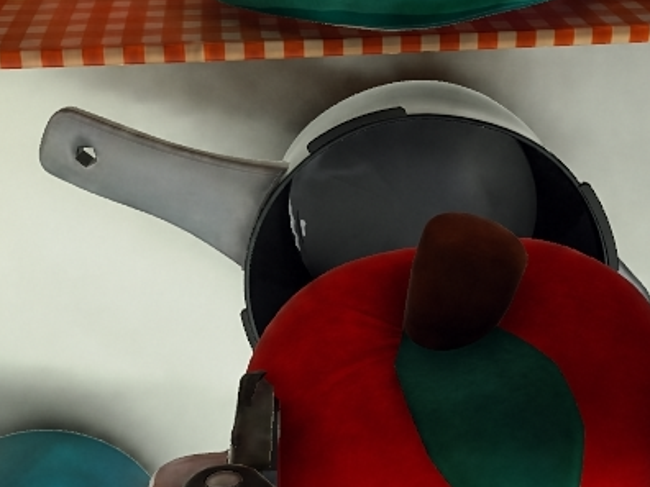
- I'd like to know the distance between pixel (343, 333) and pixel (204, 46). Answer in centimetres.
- 10.7 centimeters
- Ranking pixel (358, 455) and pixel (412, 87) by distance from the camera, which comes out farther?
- Pixel (412, 87)
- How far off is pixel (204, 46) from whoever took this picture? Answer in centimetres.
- 23.0 centimeters
